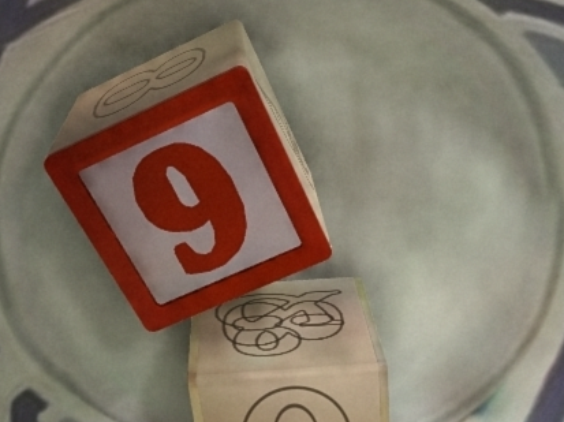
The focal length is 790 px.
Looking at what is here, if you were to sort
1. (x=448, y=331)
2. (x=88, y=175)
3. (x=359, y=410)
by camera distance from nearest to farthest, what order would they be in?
(x=88, y=175) < (x=359, y=410) < (x=448, y=331)

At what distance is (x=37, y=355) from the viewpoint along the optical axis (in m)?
0.146

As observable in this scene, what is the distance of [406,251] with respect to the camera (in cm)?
14.5

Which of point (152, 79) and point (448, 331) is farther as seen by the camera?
point (448, 331)

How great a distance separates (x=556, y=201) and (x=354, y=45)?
44 mm

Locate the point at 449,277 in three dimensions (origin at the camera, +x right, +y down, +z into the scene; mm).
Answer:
(31, 13, 147)

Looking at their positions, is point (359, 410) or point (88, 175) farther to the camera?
point (359, 410)

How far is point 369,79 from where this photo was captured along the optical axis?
0.432 ft

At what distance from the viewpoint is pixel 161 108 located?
0.096 m

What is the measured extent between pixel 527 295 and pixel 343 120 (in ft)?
0.160

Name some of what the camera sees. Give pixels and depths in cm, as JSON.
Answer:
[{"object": "wooden cube", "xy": [287, 359], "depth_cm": 11.9}]

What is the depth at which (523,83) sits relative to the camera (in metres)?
0.129

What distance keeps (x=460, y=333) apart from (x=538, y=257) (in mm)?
21

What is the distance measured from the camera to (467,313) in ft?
0.494

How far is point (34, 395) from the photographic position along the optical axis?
0.144m

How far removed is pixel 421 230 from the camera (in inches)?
5.63

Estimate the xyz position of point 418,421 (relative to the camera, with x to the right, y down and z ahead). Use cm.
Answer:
(2.8, 4.2, 15.8)

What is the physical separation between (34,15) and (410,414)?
0.104 m
